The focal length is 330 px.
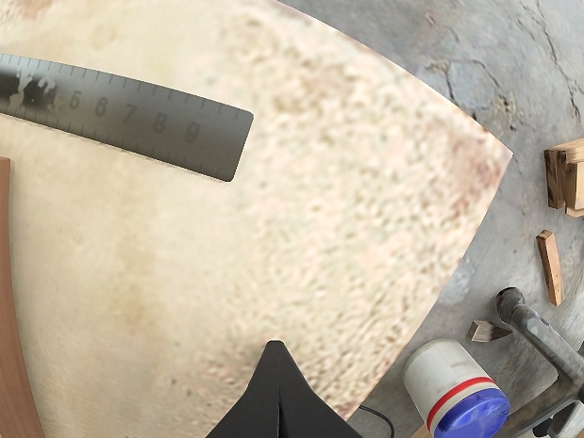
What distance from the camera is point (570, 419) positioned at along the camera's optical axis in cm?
49.2

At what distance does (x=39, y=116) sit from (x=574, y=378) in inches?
30.69

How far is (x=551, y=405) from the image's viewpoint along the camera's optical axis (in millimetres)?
441

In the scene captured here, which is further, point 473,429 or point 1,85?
point 473,429

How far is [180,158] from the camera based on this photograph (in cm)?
8.8

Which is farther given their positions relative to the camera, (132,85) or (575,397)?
(575,397)

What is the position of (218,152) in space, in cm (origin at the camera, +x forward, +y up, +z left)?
(8.9, 1.8, 2.0)

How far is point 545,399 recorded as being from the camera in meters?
0.46

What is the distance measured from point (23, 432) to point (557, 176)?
0.70 metres

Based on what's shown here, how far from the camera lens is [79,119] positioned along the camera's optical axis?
0.08 m

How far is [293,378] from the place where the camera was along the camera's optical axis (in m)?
0.07

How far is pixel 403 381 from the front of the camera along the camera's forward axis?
0.52 metres

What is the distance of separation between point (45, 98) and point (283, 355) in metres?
0.11

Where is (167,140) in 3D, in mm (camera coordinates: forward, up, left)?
(87, 22, 35)

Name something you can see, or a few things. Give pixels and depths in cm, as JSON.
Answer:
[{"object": "grey metal ruler", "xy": [208, 123], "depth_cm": 8.7}, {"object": "white jar", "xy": [438, 382], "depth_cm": 42.3}, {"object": "narrow wooden stick", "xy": [547, 261], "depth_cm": 48.5}]

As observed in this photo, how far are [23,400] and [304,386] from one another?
12.6 cm

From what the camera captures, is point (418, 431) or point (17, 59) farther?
point (418, 431)

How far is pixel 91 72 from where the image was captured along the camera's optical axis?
80 millimetres
